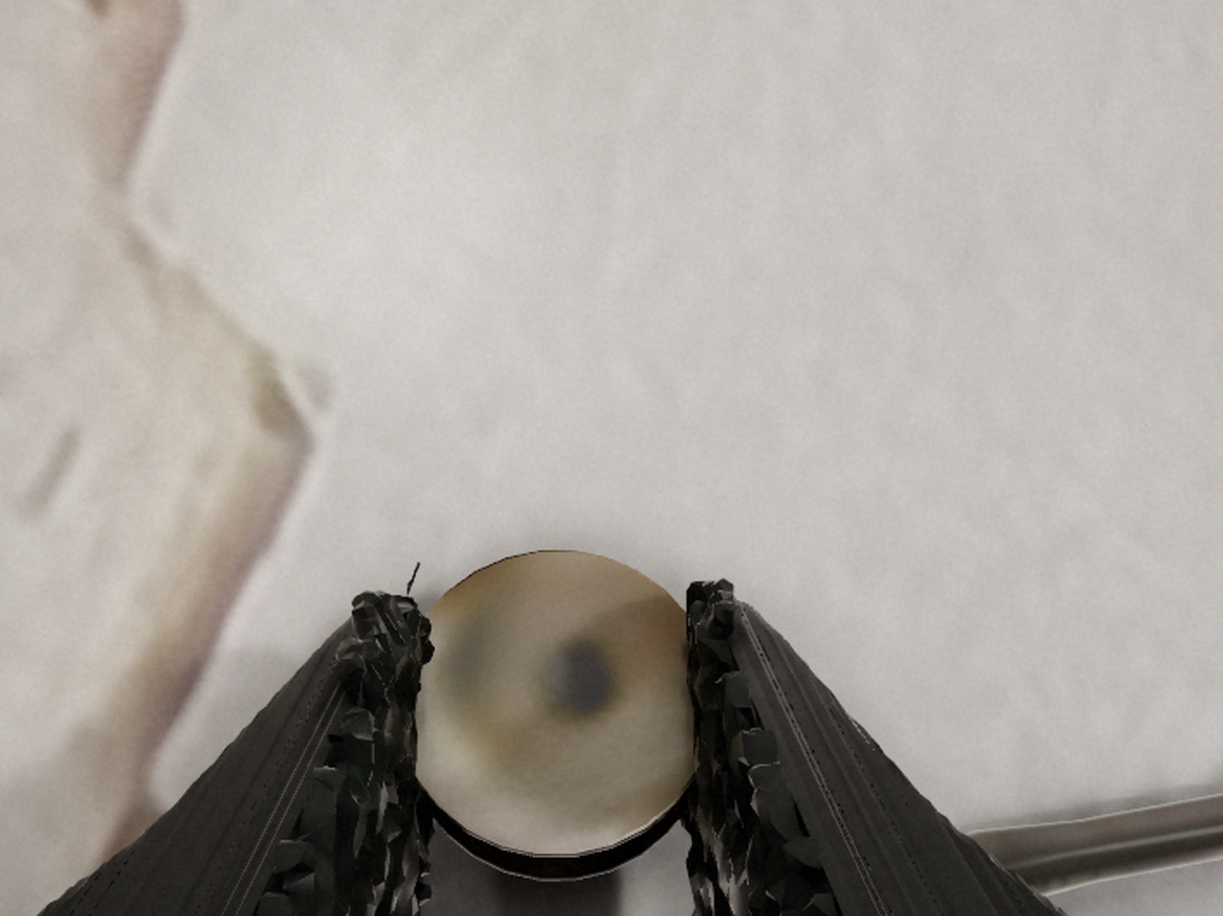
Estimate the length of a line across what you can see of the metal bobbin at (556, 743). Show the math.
True span ≈ 2.5 cm
Edge pixels: (556, 550), (556, 879)
Apparent span = 879 - 550 = 329 px
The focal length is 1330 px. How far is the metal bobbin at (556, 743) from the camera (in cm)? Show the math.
Distance = focal length × true span / apparent span = 1330 × 2.5 / 329 = 10.1 cm
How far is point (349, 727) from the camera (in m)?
0.076
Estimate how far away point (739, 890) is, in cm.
7.3
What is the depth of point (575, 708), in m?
0.097
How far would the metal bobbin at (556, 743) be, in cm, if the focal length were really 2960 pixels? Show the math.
Distance = focal length × true span / apparent span = 2960 × 2.5 / 329 = 22.5 cm
